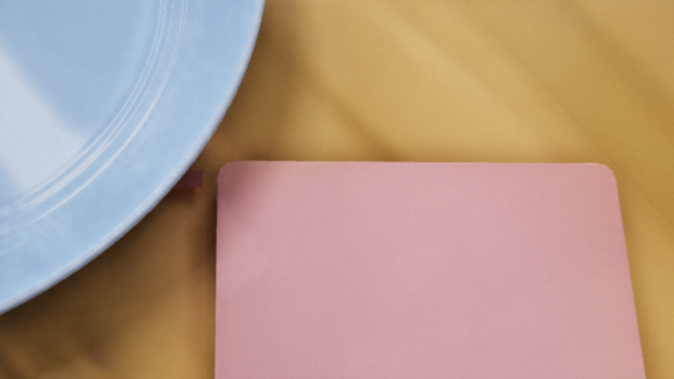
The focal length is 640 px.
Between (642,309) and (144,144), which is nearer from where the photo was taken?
(144,144)

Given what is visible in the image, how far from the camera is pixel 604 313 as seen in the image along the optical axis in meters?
0.219

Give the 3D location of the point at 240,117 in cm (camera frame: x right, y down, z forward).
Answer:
(-3.4, -2.6, 22.8)

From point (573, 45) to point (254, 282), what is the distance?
0.531ft

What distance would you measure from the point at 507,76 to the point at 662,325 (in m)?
0.110

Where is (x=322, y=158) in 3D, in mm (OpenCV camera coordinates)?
(-5, -11, 229)

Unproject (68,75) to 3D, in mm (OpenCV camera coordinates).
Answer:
(-90, -39, 215)

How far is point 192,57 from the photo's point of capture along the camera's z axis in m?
0.218

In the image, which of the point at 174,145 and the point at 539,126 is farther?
the point at 539,126

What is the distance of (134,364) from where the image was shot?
0.201m

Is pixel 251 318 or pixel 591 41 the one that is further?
pixel 591 41

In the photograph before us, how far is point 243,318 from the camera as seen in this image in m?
0.198

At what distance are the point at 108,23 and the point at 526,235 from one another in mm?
163

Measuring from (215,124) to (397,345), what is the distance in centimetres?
9.0

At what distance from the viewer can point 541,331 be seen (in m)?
0.213

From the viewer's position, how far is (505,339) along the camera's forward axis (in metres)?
0.210

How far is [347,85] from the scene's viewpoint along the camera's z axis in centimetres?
23.8

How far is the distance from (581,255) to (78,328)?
170 millimetres

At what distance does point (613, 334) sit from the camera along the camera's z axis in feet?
0.713

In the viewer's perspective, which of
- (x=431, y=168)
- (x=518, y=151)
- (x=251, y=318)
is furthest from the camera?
(x=518, y=151)

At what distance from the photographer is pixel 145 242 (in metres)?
0.211

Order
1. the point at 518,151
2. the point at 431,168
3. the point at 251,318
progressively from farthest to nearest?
1. the point at 518,151
2. the point at 431,168
3. the point at 251,318

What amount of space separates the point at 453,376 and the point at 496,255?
43 millimetres
